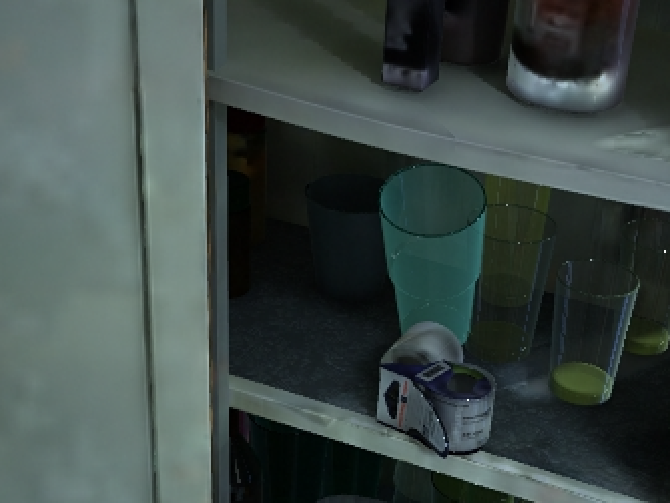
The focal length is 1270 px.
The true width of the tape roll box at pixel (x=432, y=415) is ten centimetres.
